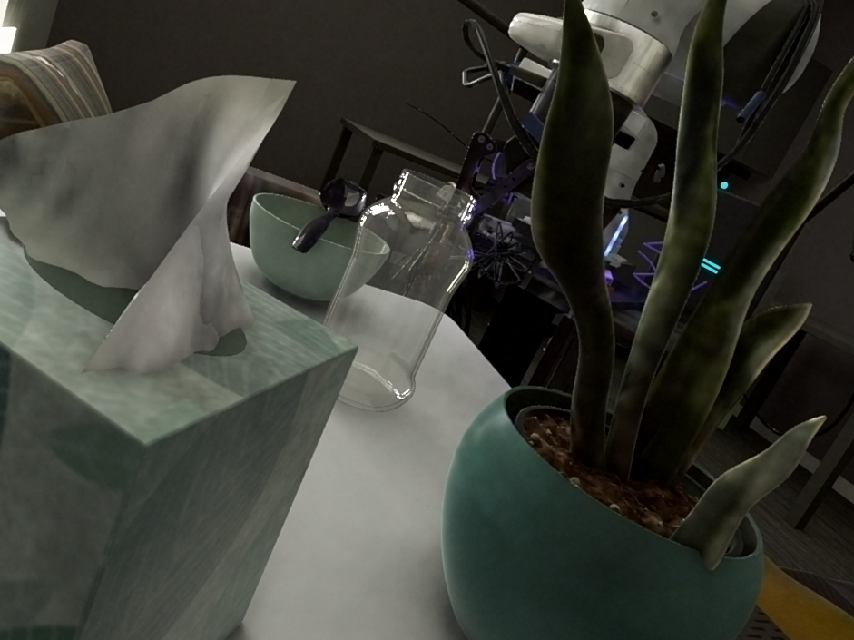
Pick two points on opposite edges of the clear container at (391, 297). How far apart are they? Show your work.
Physical size ≈ 17.1 cm
Endpoints: (346, 403), (441, 181)
Size in the image = √((441 − 346)² + (403 − 181)²) = 241 px
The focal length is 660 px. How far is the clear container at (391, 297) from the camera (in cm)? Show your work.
Distance from the camera = focal length × physical size ÷ size in the image = 660 × 17.1 ÷ 241 = 46.8 cm
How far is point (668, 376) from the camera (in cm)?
31.0
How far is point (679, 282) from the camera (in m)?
0.290
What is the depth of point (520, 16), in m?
0.518
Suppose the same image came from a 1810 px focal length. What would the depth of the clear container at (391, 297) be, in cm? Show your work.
Distance from the camera = focal length × physical size ÷ size in the image = 1810 × 17.1 ÷ 241 = 128.4 cm
